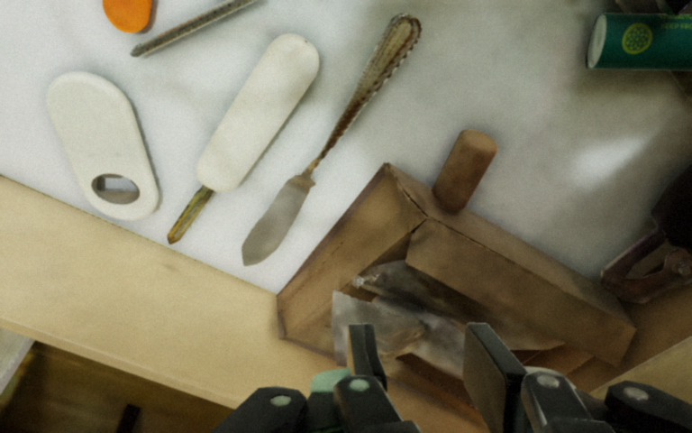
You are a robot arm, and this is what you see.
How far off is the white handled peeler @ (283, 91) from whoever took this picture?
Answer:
26.5 cm
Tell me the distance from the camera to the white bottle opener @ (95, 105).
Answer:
28.4 cm
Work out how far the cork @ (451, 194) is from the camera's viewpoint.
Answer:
29.5 cm
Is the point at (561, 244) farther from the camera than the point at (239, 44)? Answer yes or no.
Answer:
yes
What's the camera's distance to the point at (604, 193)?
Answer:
31.9 cm
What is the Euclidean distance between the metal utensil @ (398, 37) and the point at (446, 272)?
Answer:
13.5 cm
